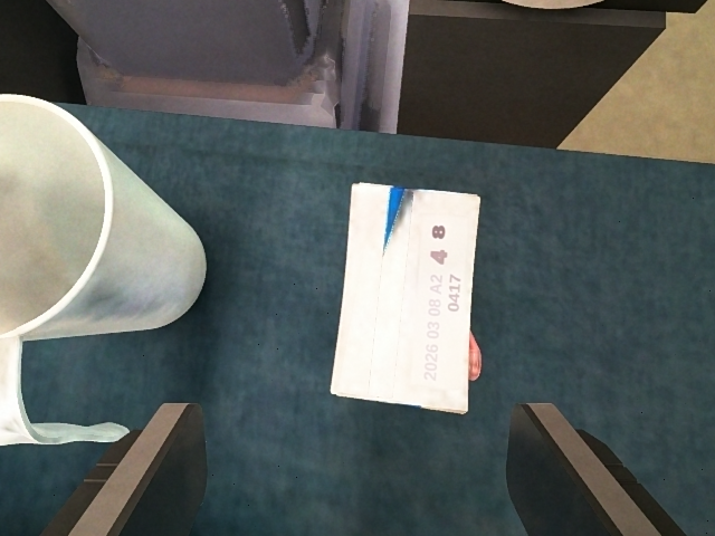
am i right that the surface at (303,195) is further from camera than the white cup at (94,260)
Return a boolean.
true

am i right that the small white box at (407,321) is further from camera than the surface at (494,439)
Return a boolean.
false

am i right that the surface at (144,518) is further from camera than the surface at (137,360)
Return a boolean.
false

